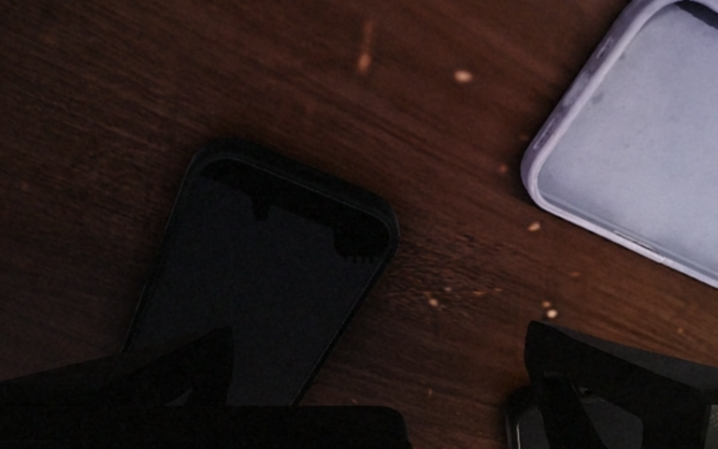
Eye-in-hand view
Fingers up or down in cam image for the black phone case located at (387, 213): up
range to the surface at (686, 313) from gripper tips: 14.2 cm
the surface at (395, 331)/the surface at (172, 334) closer to jaws: the surface at (395, 331)
fingertip advance needed to reach the black phone case located at (387, 213): 3.4 cm
